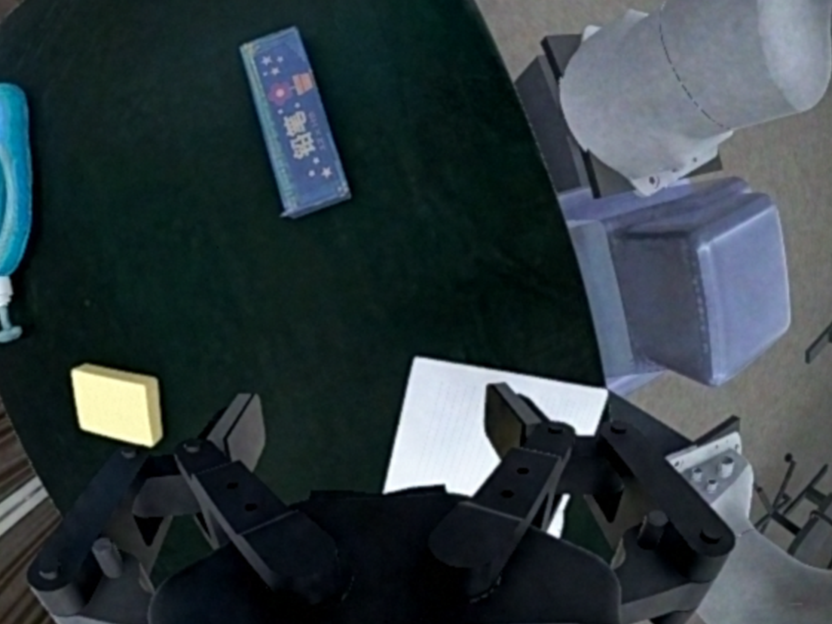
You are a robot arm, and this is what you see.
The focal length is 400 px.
Which is the shorter reach from the fingertips, the yellow sponge or the point at (134, 78)? Reply in plain English. That would be the yellow sponge.
tool tip to the blue pencil case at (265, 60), in tool frame
Reply in plain English. Move 8.9 cm left, 22.0 cm up and 18.2 cm forward.
How far must the jaws travel forward to reach the level of the point at (629, 33)? Reply in plain English. About 10.3 cm, forward only.
How far does the arm still need to advance before the fingertips are even with the point at (92, 452)? Reply in plain English. It's 19.3 cm.
What left-right and up-down translation of the end effector aligns it with the point at (629, 33), leaving depth alone? Reply in plain English. Move the gripper 20.5 cm right and 23.6 cm up.
